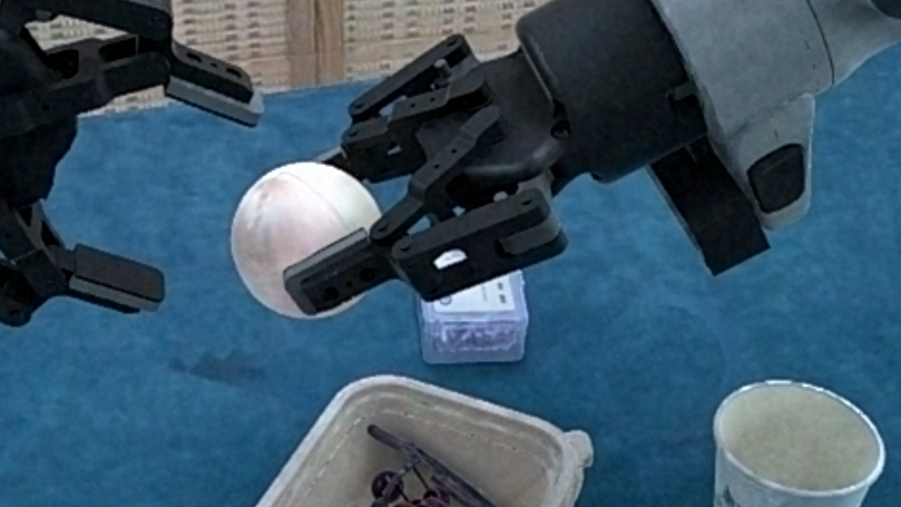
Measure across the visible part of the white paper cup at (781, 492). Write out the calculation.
Actual size ≈ 6.4 cm
Endpoints: (715, 492), (864, 494)
Apparent size = sqrt((864 - 715)^2 + (494 - 492)^2) = 149 px
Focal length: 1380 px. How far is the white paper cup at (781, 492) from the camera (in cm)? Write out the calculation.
Depth = focal length * actual size / apparent size = 1380 * 6.4 / 149 = 59.3 cm
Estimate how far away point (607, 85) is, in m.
0.50
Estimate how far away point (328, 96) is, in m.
1.03
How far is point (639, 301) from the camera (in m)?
0.82
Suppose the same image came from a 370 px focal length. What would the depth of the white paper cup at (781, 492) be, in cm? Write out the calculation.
Depth = focal length * actual size / apparent size = 370 * 6.4 / 149 = 15.9 cm
